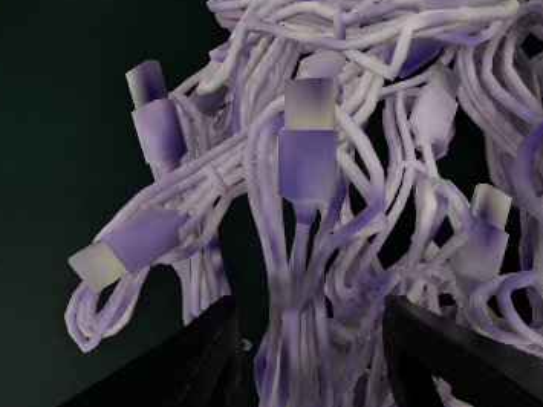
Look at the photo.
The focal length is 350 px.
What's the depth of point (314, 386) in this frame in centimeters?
In this image, the depth of point (314, 386) is roughly 9.9 centimeters.

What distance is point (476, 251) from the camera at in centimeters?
The z-distance from the camera to point (476, 251) is 9.7 centimeters.

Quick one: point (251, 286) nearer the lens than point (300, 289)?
no

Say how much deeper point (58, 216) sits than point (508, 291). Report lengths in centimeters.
Measured from the camera, point (58, 216) sits behind point (508, 291) by 4.8 centimeters.

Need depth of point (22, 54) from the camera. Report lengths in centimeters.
The depth of point (22, 54) is 14.6 centimeters.

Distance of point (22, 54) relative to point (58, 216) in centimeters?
The Euclidean distance from point (58, 216) to point (22, 54) measures 7.0 centimeters.

